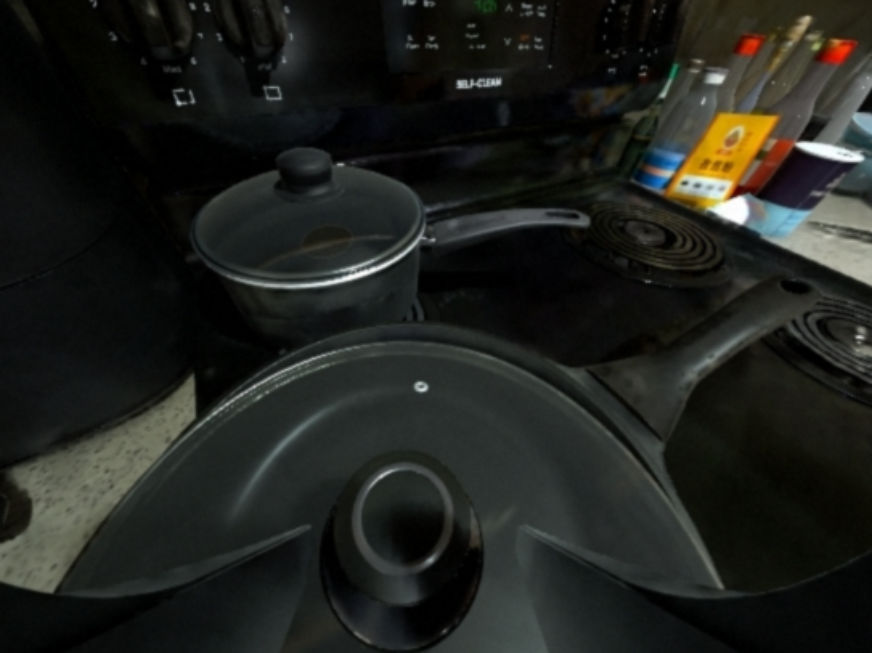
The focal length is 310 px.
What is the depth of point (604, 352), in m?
0.313
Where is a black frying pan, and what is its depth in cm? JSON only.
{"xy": [636, 389], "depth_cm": 19.3}
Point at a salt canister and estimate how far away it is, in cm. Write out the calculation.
Location: (795, 194)
Edge pixels: (782, 162), (820, 201)
Apparent span = √((820 - 782)² + (201 - 162)²) = 54 px
Physical span ≈ 9.1 cm
Distance = focal length × physical span / apparent span = 310 × 9.1 / 54 = 52.2 cm
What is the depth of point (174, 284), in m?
0.316
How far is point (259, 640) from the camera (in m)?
0.077
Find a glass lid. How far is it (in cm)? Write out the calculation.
Location: (331, 209)
Edge pixels: (196, 216), (425, 216)
Apparent span = 425 - 196 = 229 px
Physical span ≈ 19.0 cm
Distance = focal length × physical span / apparent span = 310 × 19.0 / 229 = 25.7 cm
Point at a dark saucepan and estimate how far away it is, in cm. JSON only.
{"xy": [297, 304], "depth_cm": 22.8}
